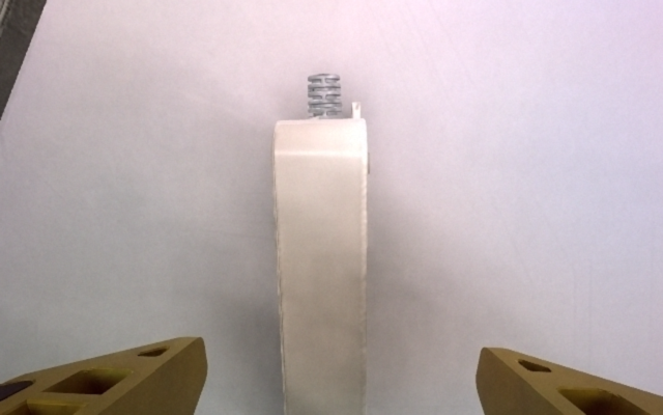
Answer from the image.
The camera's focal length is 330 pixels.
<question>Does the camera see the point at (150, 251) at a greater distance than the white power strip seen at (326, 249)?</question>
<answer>Yes</answer>
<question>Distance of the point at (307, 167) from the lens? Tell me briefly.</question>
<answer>The camera is 3.6 in from the point at (307, 167).</answer>
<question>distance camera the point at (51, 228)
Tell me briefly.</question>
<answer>It's 6.8 in away.</answer>
